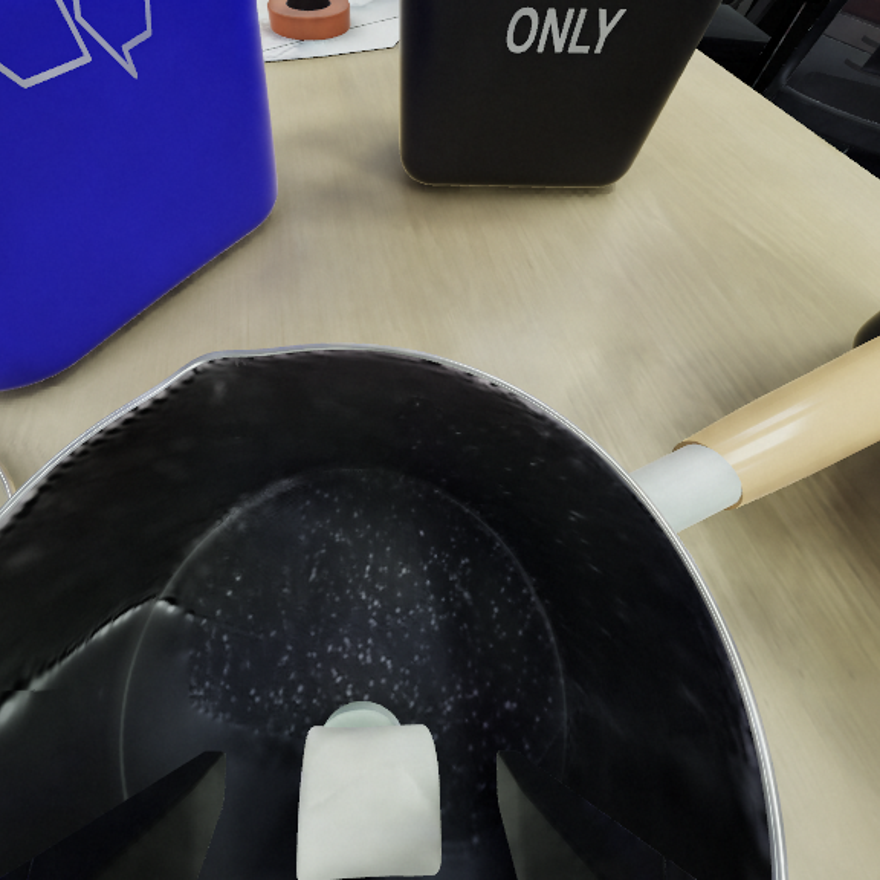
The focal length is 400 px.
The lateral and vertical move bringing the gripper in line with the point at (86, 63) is 0.105 m to the left and 0.216 m up.
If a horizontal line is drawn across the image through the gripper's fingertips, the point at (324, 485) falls above it.
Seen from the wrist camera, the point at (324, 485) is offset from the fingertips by 0.021 m to the left.
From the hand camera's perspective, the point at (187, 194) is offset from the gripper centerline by 0.212 m up.
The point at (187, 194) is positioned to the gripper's left.
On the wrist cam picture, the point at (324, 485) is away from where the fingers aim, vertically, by 0.061 m up.
